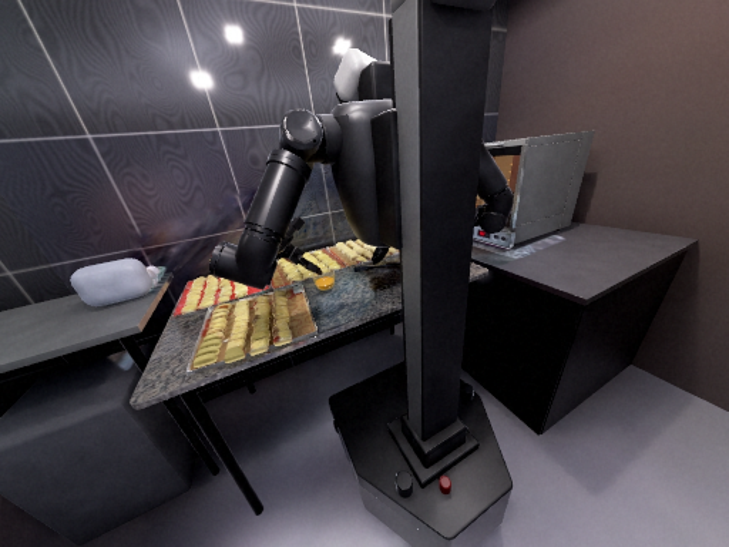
Operator: whats closer to the camera the grey oven at <556, 208> or the baking tray at <294, 302>
Format: JSON
Robot: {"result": "baking tray"}
Operator: Give me the difference in range between the white rounded block at <108, 291> and pixel <420, 269>, the first being farther. [millimetres] Format: JSON
Robot: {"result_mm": 347}
Operator: Which one's further back, pixel <679, 240> or pixel <632, 351>? Format: JSON
Robot: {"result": "pixel <632, 351>"}
Operator: Find the distance between pixel <59, 455> and the camera. [millimetres] Format: JSON
Robot: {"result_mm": 788}
Operator: Camera-wise, pixel <625, 259> or pixel <73, 339>, which is closer? Format: JSON
Robot: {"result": "pixel <73, 339>"}
